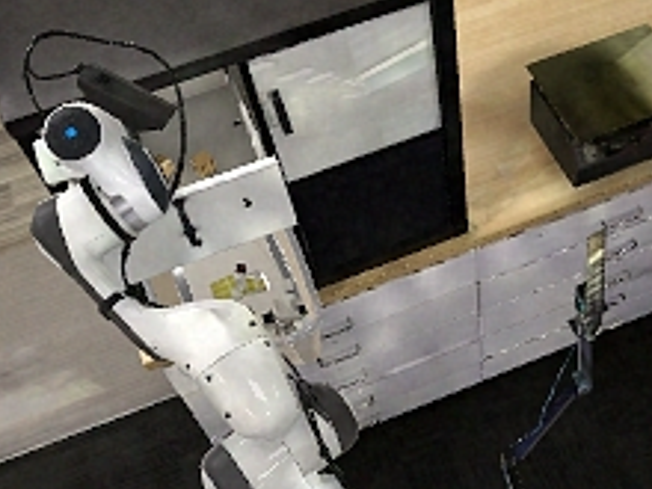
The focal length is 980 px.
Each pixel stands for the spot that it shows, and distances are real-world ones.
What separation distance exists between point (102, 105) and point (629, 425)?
77.92 inches

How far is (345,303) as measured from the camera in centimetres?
230.7

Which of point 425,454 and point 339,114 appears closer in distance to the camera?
point 339,114

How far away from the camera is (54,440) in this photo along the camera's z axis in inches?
124.26

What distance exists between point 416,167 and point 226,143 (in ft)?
1.51

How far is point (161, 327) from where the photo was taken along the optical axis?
4.184 feet

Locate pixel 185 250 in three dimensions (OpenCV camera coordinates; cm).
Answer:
(-22.3, 1.1, 164.4)

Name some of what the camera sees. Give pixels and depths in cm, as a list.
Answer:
- dark rectangular box [597,96]: 223.1 cm

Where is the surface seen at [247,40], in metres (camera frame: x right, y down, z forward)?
(-0.123, -0.331, 1.653)

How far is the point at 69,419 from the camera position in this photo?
3.19 meters

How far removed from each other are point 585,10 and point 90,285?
1.81 meters

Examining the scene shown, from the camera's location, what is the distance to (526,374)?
298.5 centimetres

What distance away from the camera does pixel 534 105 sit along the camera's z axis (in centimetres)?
235.1

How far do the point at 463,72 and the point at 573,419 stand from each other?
1.09 meters

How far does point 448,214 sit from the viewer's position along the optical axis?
2.24 m

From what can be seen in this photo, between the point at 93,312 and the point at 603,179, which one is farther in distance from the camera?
the point at 93,312

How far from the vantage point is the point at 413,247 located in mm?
2254

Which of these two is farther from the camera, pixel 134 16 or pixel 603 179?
pixel 603 179
